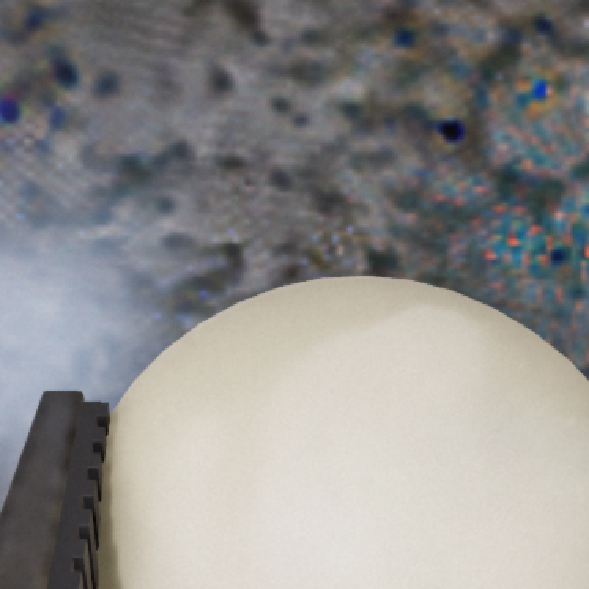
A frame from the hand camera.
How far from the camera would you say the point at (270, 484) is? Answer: 11.4 centimetres.
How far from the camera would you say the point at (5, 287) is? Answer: 17.5 centimetres.
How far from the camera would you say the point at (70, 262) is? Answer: 17.6 centimetres.
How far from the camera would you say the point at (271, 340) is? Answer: 12.4 centimetres.
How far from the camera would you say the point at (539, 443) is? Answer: 11.9 centimetres.
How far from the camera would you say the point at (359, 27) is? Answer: 18.3 centimetres.
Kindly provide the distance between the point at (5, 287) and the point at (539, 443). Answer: 8.9 centimetres.
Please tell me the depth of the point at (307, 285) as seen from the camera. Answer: 13.5 centimetres.
